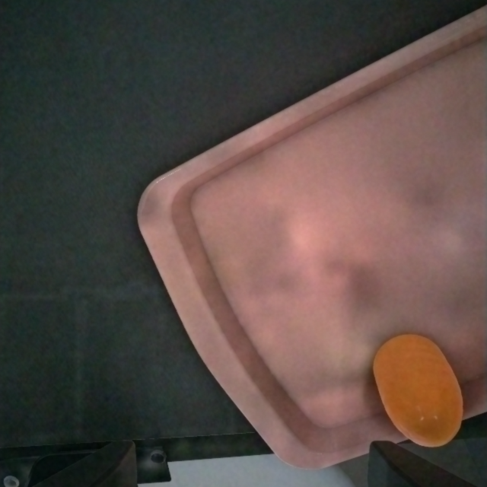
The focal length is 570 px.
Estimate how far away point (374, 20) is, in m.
0.200
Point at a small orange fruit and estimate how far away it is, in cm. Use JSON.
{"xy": [426, 389], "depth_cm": 21.7}
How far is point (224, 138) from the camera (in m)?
0.218
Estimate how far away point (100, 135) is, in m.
0.221
